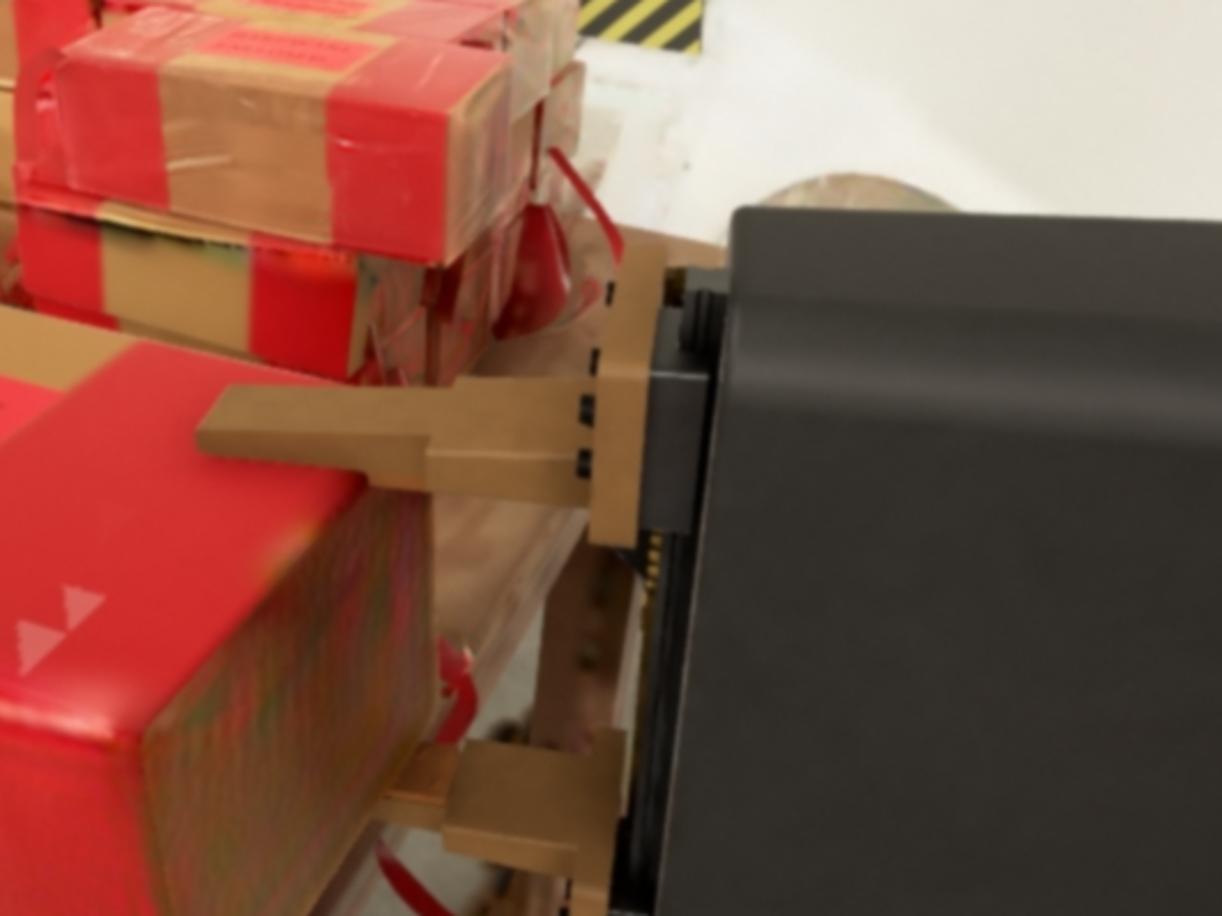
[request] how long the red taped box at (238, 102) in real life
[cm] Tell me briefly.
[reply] About 20.8 centimetres, I think.
